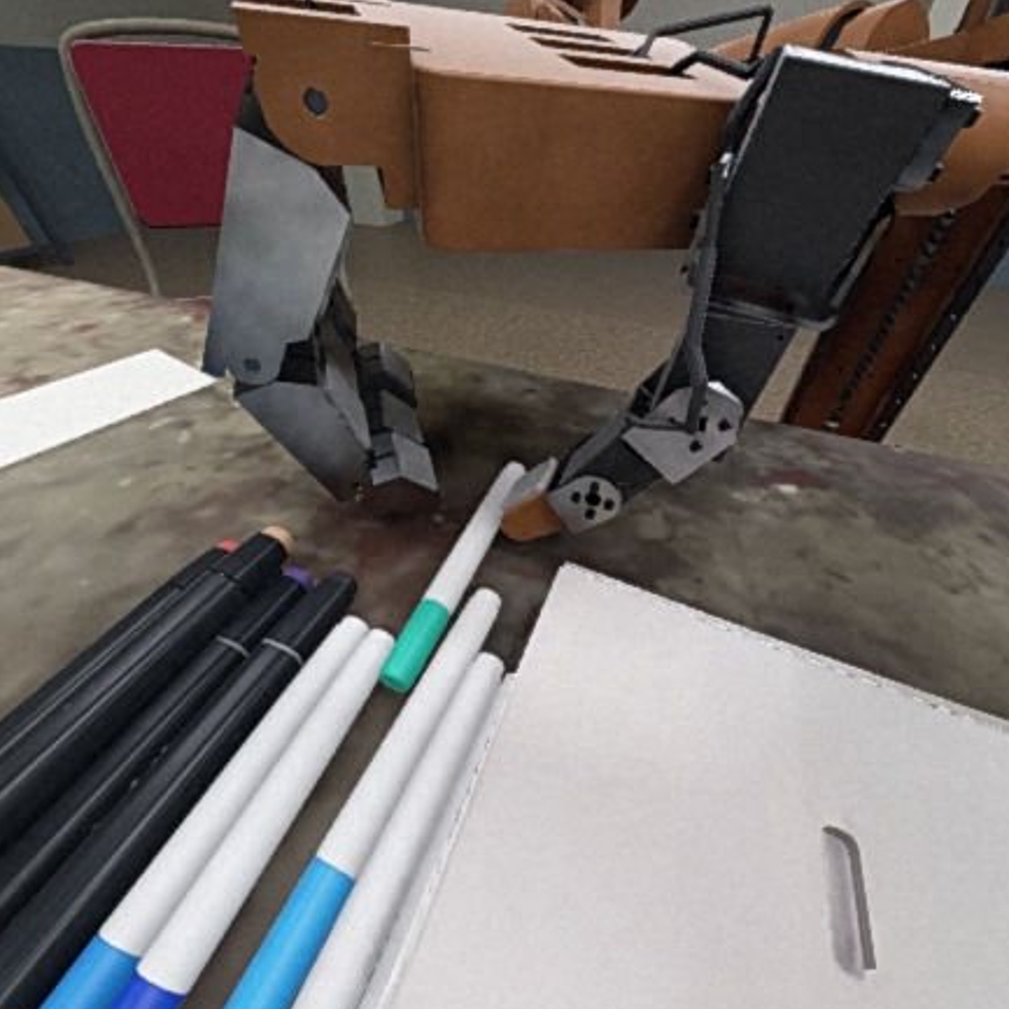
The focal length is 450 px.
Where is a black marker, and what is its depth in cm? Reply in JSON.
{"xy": [185, 625], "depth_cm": 14.4}
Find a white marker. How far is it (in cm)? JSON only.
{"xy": [448, 595], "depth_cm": 17.6}
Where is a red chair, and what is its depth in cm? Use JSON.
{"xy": [157, 92], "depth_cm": 89.8}
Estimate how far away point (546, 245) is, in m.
0.126
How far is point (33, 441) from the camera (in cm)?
26.3
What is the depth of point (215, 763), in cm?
13.1
